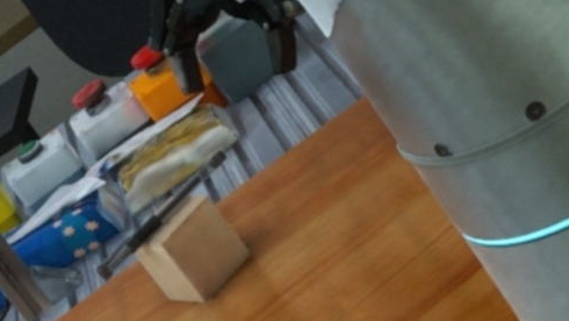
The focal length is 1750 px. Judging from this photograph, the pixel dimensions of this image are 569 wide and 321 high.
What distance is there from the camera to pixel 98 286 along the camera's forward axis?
5.178ft

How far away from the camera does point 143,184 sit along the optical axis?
1.664 meters

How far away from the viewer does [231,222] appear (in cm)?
151.1

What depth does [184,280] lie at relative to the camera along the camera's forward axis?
4.603 ft

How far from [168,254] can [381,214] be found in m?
0.174

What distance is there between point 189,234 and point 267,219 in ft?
0.313

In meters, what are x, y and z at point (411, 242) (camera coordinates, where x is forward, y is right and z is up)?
(1.277, 0.092, -0.059)

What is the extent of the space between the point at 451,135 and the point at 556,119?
4.6 centimetres

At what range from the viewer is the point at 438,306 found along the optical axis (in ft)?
3.861

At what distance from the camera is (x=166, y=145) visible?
1680mm

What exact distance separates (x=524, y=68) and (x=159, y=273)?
28.30 inches

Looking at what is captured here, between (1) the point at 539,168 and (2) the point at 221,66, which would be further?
(2) the point at 221,66

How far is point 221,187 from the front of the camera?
1.596m

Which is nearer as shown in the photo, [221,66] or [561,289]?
[561,289]

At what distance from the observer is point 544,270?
0.799 metres

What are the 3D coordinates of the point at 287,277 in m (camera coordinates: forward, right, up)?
(1.354, 0.002, -0.090)
